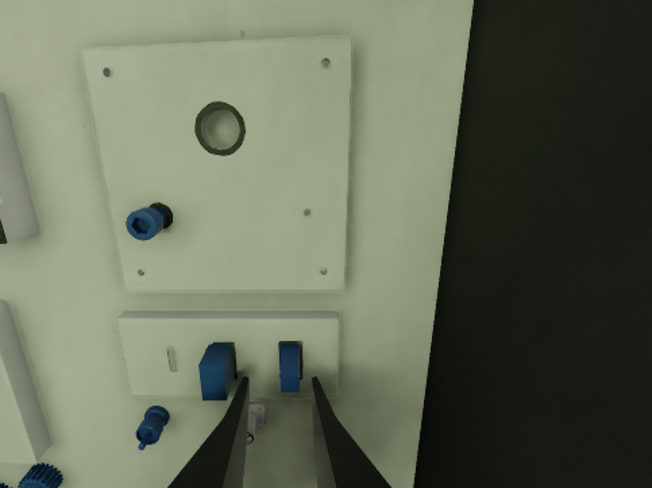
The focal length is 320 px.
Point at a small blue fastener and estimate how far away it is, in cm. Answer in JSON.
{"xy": [153, 217], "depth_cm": 12.9}
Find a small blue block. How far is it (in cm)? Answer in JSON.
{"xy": [293, 349], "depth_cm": 16.0}
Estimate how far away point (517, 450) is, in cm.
19.6
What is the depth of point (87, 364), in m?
0.185
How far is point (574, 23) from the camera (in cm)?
13.1
